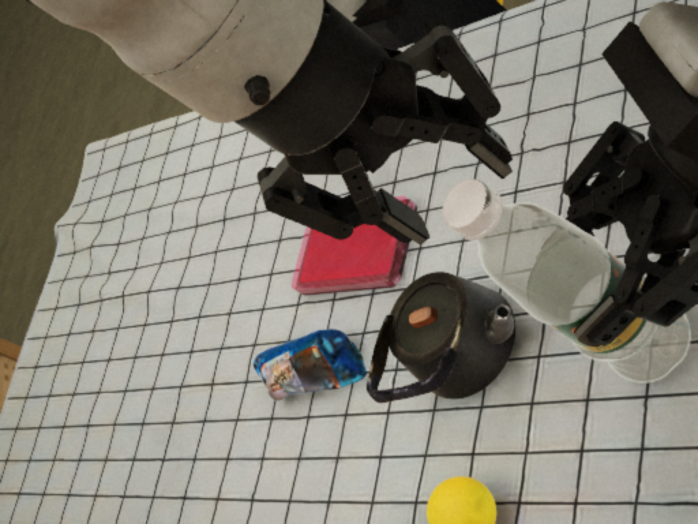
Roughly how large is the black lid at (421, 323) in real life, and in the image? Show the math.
Real size ≈ 6.0 cm
Endpoints: (401, 345), (453, 292)
Apparent size = √((453 - 401)² + (345 - 292)²) = 74 px
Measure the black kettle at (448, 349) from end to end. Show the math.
Real size ≈ 10.1 cm
Endpoints: (381, 327), (504, 368)
Apparent size = √((504 - 381)² + (368 - 327)²) = 130 px
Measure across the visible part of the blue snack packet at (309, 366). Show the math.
Real size ≈ 4.9 cm
Endpoints: (299, 338), (318, 390)
Apparent size = √((318 - 299)² + (390 - 338)²) = 55 px
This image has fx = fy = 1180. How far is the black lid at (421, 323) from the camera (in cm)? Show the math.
Depth = focal length × real size / apparent size = 1180 × 6.0 / 74 = 95.7 cm
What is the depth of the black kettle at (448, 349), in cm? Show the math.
Depth = focal length × real size / apparent size = 1180 × 10.1 / 130 = 91.7 cm
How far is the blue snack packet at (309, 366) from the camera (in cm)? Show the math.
Depth = focal length × real size / apparent size = 1180 × 4.9 / 55 = 105.1 cm
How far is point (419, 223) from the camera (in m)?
0.689
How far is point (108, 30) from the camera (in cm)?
51.0
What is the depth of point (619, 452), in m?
0.822
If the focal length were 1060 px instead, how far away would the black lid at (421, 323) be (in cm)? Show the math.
Depth = focal length × real size / apparent size = 1060 × 6.0 / 74 = 85.9 cm
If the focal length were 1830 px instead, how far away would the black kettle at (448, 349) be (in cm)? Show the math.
Depth = focal length × real size / apparent size = 1830 × 10.1 / 130 = 142.2 cm
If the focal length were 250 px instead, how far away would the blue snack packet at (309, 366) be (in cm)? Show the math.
Depth = focal length × real size / apparent size = 250 × 4.9 / 55 = 22.3 cm
